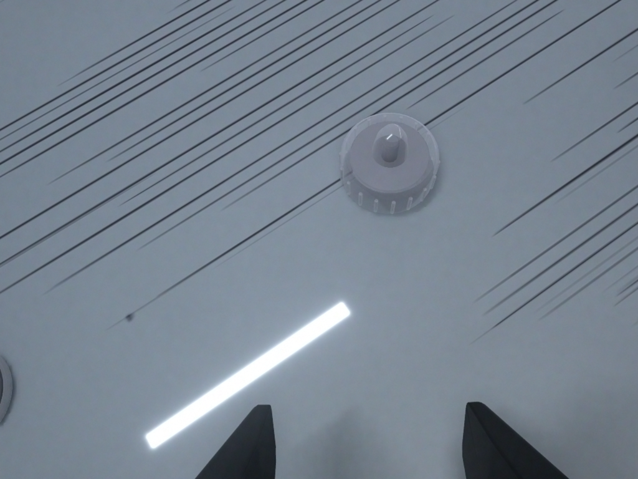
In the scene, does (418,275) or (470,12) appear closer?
(418,275)

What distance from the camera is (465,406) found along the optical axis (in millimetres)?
144

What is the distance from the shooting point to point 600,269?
154 millimetres

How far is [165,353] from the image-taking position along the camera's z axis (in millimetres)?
154

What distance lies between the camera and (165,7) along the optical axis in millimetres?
198

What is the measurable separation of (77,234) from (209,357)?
61mm

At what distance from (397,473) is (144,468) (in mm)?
70

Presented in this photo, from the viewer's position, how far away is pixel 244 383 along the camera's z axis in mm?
150

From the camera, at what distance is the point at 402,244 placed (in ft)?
0.527

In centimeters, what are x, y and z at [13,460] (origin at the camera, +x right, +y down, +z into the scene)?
(-8.6, 6.2, 14.7)

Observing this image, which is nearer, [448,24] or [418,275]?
[418,275]

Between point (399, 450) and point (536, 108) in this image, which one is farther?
point (536, 108)

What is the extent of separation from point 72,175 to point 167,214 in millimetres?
37

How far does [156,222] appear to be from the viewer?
16.8 cm

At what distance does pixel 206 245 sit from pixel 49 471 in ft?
0.252

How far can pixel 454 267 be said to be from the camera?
15.7 cm

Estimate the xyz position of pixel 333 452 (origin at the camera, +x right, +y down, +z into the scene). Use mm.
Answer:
(4, 58, 142)

